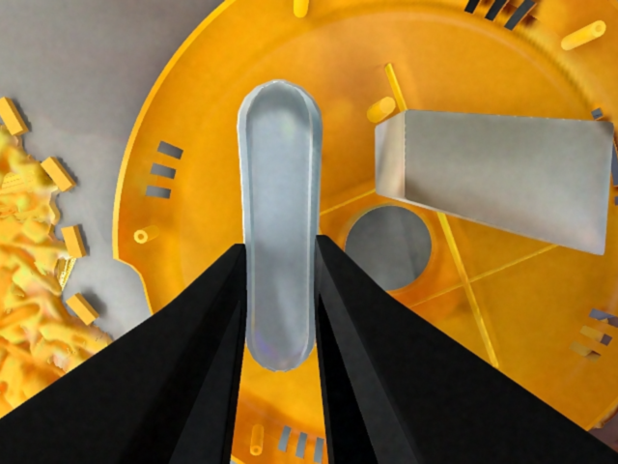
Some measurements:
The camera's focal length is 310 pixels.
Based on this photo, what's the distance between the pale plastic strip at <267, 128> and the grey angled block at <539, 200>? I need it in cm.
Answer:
Roughly 7.9 cm.
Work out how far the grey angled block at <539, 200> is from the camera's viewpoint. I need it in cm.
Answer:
Maybe 9.3 cm.
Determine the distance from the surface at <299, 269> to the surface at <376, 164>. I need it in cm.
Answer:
Somewhere around 5.2 cm.
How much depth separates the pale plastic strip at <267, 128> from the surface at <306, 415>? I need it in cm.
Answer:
5.9 cm behind.
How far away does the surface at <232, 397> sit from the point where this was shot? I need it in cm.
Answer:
Around 6.6 cm.
